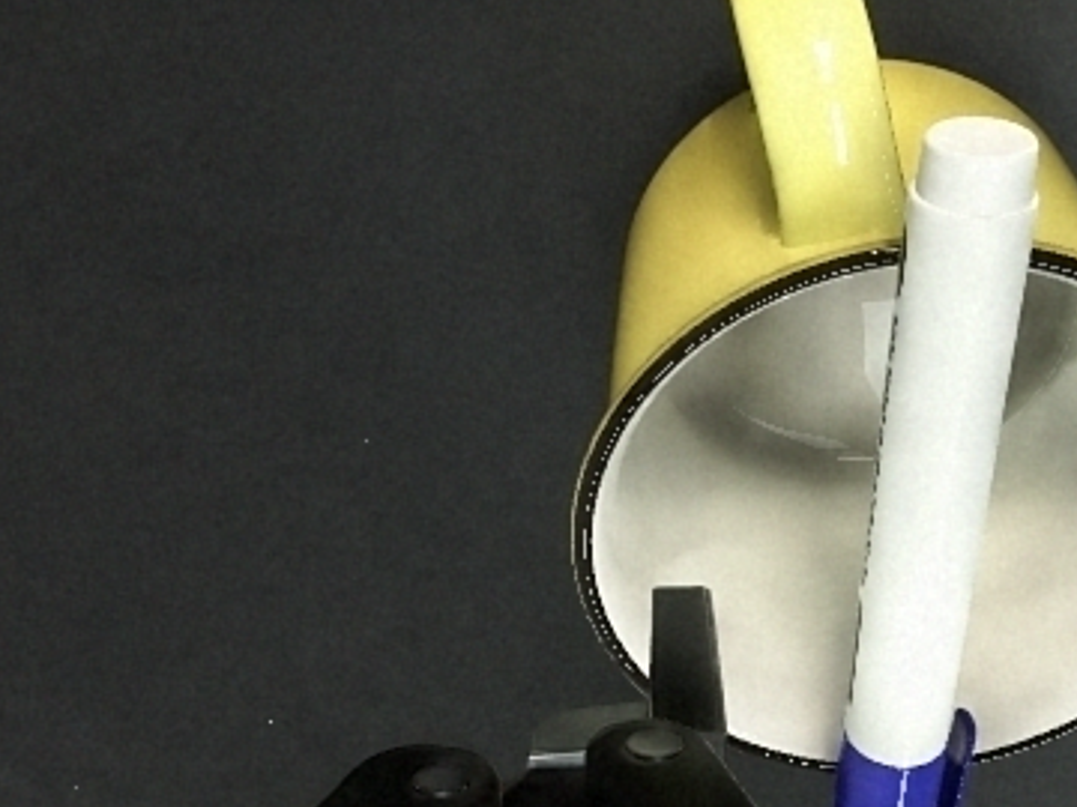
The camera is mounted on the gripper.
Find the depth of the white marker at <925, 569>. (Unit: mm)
About 181 mm
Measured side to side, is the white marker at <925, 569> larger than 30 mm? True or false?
False
